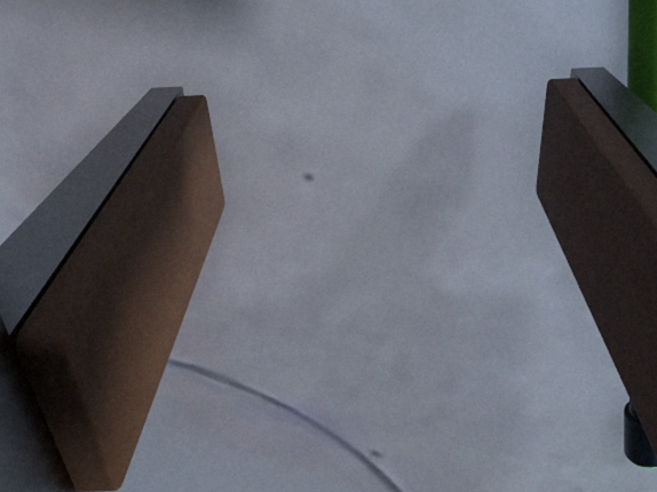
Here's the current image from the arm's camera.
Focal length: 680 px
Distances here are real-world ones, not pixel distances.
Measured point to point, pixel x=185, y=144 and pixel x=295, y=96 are 2 inches apart.
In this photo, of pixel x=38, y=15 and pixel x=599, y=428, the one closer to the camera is pixel x=38, y=15.
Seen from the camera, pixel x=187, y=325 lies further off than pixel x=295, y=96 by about 1 inch.
